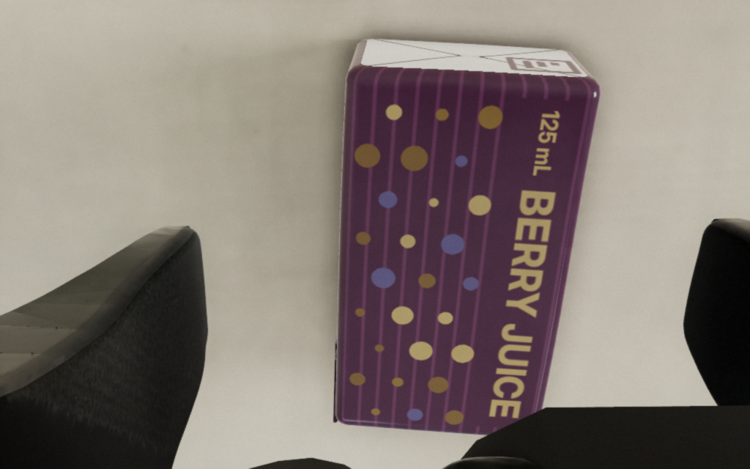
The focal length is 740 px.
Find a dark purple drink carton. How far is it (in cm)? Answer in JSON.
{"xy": [455, 298], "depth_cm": 16.1}
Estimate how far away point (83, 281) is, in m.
0.086
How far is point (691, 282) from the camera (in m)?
0.117
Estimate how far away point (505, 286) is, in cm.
15.9
